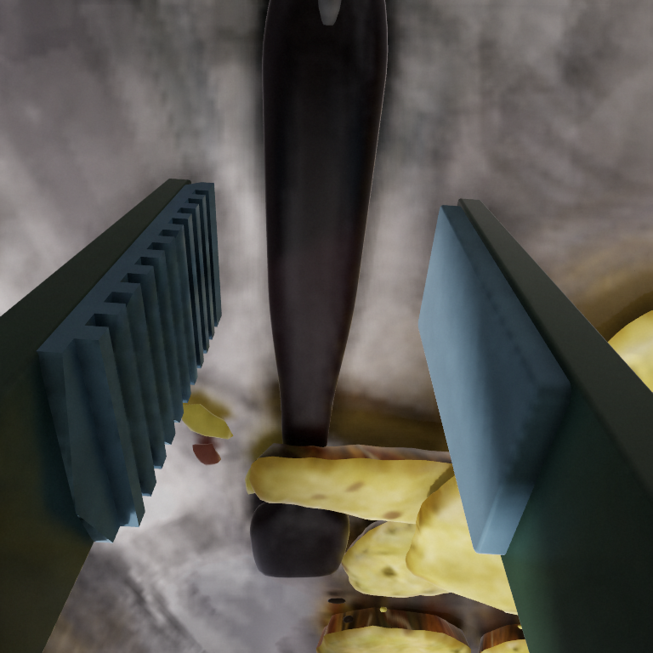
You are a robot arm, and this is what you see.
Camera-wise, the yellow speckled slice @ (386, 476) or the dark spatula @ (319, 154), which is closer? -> the dark spatula
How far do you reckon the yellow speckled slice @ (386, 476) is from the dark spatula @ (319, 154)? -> 9.1 centimetres
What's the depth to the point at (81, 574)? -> 16.1 centimetres
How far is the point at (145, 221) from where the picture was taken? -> 6.2 centimetres
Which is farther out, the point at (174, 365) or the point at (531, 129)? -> the point at (531, 129)
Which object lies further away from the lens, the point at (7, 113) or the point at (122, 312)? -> the point at (7, 113)
